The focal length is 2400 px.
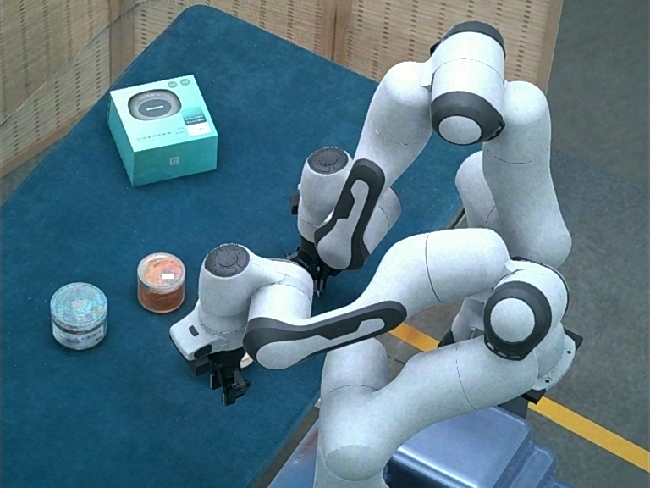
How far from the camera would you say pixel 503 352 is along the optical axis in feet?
11.886

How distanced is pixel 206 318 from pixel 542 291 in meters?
0.551

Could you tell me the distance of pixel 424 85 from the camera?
3831mm

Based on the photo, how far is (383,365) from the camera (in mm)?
3796

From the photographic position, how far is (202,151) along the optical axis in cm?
450.7

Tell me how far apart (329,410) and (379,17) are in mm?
1627

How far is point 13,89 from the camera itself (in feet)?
17.339

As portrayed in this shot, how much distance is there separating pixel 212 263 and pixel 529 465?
2.619 ft

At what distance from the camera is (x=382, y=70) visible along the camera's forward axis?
17.369 feet

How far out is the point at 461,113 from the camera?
3.745 metres

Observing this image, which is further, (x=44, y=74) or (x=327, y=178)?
(x=44, y=74)

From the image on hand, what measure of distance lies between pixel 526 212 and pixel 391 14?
1.286m

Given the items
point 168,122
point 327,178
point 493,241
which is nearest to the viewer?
point 493,241

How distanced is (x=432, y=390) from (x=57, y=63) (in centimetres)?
193.9

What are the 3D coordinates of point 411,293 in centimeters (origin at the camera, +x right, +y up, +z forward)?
(13.2, -7.5, 366.3)

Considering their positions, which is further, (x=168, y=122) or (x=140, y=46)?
(x=140, y=46)

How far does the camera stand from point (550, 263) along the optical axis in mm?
3998

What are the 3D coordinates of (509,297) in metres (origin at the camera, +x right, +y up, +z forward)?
(0.274, -0.080, 3.573)

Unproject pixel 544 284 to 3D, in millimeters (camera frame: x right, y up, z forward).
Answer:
(331, -61, 3626)

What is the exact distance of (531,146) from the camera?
3863mm

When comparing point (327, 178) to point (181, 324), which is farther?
point (327, 178)

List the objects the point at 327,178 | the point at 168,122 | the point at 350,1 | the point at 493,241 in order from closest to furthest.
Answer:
the point at 493,241 → the point at 327,178 → the point at 168,122 → the point at 350,1

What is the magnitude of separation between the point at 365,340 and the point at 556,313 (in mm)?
346
